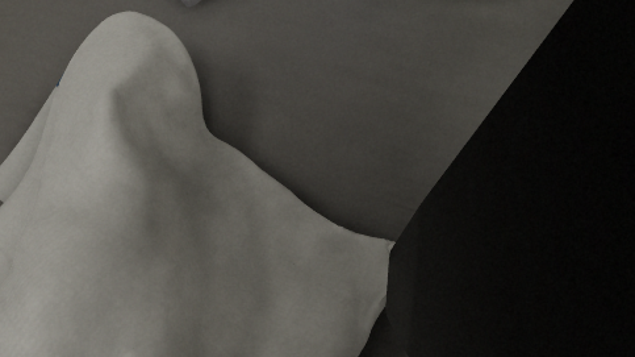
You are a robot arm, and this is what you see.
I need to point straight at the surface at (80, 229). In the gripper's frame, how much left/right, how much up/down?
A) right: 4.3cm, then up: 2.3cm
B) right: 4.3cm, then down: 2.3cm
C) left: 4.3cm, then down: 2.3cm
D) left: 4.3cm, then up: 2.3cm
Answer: C
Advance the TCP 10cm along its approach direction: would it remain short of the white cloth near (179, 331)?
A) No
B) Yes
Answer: A
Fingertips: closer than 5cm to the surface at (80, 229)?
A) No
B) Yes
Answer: A
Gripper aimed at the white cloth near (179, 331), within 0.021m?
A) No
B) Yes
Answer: A
